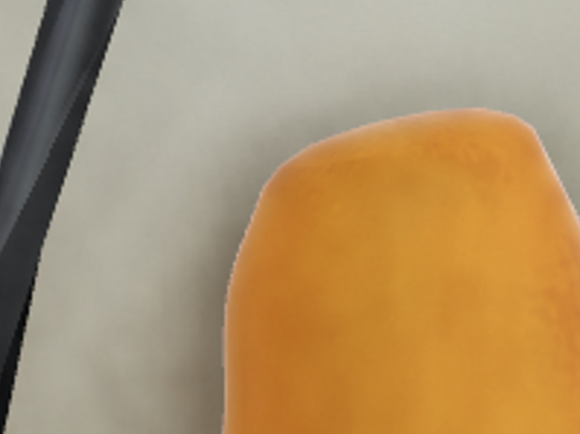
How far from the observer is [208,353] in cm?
22.1

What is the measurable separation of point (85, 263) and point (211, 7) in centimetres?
4.5

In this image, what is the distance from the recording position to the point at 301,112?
0.21 meters

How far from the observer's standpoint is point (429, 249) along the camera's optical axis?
0.17 m

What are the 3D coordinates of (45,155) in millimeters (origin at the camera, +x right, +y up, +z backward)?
(-19, 5, -107)

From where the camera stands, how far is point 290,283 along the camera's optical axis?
175mm

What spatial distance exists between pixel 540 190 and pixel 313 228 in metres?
0.03

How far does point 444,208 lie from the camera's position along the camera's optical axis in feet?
0.56

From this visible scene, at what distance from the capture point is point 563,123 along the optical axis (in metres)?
0.22

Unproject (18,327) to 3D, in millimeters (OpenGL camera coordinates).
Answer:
(-21, -9, -107)

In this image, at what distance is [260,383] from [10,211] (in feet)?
0.26

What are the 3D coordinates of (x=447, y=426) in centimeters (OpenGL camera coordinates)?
(2.0, -2.7, -16.7)

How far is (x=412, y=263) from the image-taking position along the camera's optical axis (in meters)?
0.17

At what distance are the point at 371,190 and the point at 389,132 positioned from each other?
1.2 centimetres

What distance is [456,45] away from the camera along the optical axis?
8.49 inches

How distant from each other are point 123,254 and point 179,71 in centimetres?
3.1

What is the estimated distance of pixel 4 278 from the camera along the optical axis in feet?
0.35

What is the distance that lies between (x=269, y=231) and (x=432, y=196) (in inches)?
0.96
